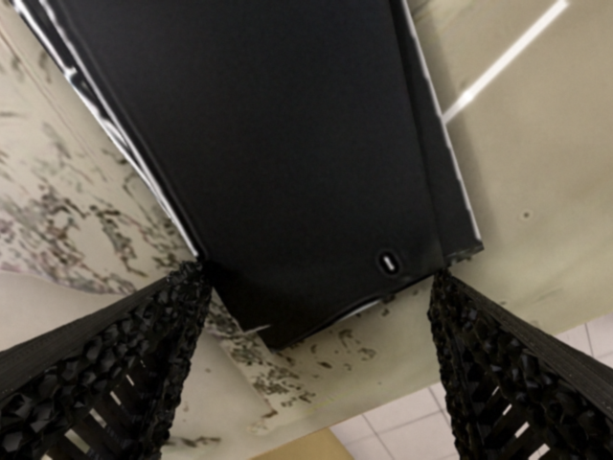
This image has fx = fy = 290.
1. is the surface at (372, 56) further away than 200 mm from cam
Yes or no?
No.
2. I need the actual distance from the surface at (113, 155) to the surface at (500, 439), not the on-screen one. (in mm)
136 mm.
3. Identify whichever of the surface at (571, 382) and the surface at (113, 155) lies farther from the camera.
The surface at (113, 155).
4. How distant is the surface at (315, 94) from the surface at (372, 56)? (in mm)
17 mm.
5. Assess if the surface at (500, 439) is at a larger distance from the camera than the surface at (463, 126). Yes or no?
No.
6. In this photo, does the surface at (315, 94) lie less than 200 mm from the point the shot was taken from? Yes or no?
Yes.
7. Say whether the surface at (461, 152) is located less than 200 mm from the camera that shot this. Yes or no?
Yes.
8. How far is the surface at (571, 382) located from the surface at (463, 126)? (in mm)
72 mm.
